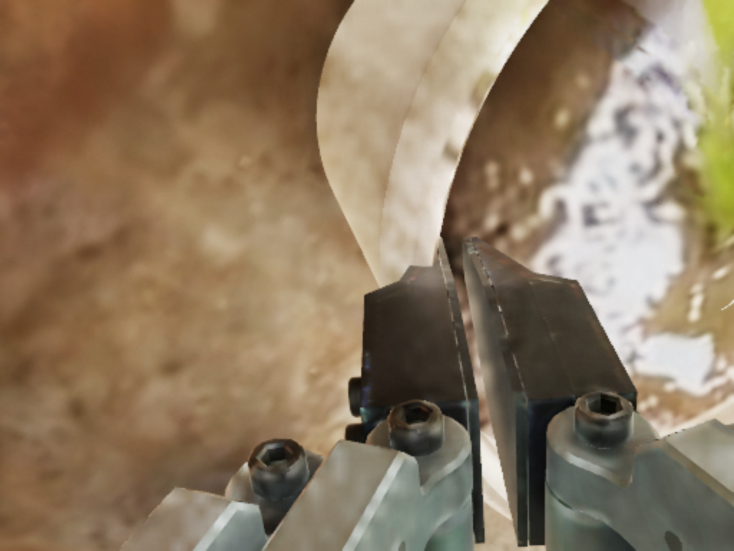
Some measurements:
Operator: Estimate how far from the lens pixel column 571, row 244 is. I need it in centimetres. Return JSON.
Robot: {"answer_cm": 14.4}
Operator: is pixel column 415, row 520 behind pixel column 523, row 39 depth-wise
Return JSON.
Robot: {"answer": false}
Operator: Depth reading at pixel column 716, row 218? I need it in centimetres. Return JSON.
Robot: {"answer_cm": 14.5}
Operator: Depth of pixel column 394, row 333 minus depth of pixel column 403, row 449? I need it in centimetres. Return JSON.
Robot: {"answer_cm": 2.3}
Operator: camera to pixel column 558, row 185 distance pls
I need it in centimetres. Return JSON.
Robot: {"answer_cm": 13.9}
Operator: Find the distance between pixel column 558, row 185 and pixel column 403, row 449. I need it in centimetres. Return JSON.
Robot: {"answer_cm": 8.4}
Operator: Please give distance of pixel column 523, row 39 from pixel column 571, row 244. I need it in centimetres. Return JSON.
Robot: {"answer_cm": 4.0}
